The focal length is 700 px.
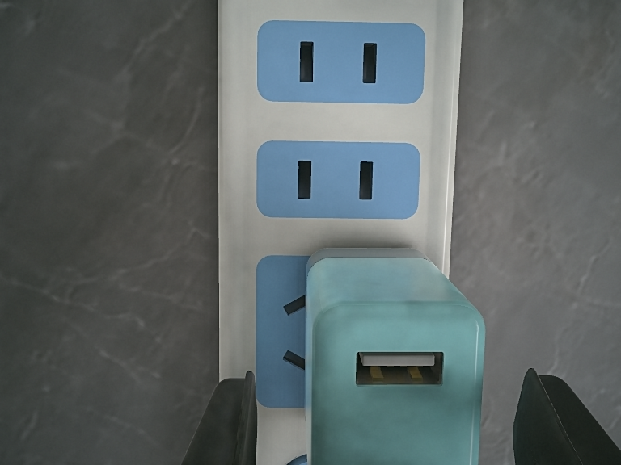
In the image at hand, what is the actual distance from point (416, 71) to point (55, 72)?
8.7cm

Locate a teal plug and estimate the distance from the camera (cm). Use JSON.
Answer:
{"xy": [391, 353], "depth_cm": 10.7}

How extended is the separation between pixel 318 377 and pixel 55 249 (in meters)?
0.10

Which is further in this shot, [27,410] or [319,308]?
[27,410]

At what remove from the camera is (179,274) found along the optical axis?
0.586ft

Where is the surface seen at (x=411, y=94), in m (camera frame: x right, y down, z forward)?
(0.021, -0.028, 0.144)

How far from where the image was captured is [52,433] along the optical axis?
185 mm

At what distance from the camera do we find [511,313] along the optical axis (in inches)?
7.21

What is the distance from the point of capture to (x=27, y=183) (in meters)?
0.17

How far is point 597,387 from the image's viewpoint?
0.19m

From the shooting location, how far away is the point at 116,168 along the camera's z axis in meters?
0.17

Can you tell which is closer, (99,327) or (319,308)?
(319,308)

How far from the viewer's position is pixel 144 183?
174mm

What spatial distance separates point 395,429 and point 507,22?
108 millimetres

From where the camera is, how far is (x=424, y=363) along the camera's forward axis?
0.350 feet

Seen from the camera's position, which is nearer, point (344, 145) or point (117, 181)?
point (344, 145)

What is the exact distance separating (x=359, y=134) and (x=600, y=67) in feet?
0.23

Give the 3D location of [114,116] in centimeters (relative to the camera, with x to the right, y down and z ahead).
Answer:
(-4.8, -2.8, 17.1)
